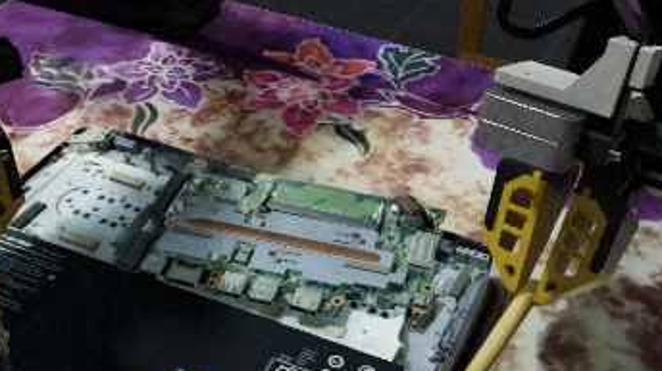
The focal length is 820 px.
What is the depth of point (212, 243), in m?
0.468
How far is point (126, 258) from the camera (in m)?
0.453
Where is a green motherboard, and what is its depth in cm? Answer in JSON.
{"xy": [360, 214], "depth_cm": 50.0}
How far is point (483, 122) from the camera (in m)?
0.337
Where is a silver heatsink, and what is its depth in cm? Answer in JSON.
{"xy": [222, 235], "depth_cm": 47.3}
